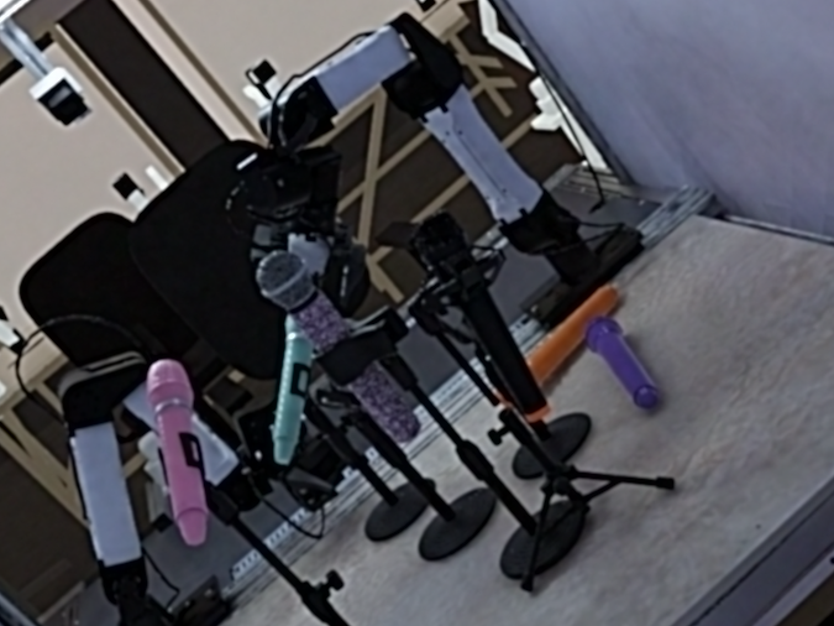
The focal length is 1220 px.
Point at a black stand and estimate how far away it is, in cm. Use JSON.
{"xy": [399, 511], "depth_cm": 158.3}
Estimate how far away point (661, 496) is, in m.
1.246
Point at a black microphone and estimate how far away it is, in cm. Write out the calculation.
Position in the image: (484, 323)
Opposite edges: (473, 297), (537, 420)
Span in the image = sqrt((537 - 473)**2 + (420 - 297)**2) = 139 px
Actual span ~ 14.7 cm
Depth = focal length * actual span / span in the image = 1220 * 14.7 / 139 = 129.0 cm
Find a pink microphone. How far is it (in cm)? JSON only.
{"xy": [173, 401], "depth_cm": 121.0}
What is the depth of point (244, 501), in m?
1.706
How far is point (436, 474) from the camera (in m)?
1.633
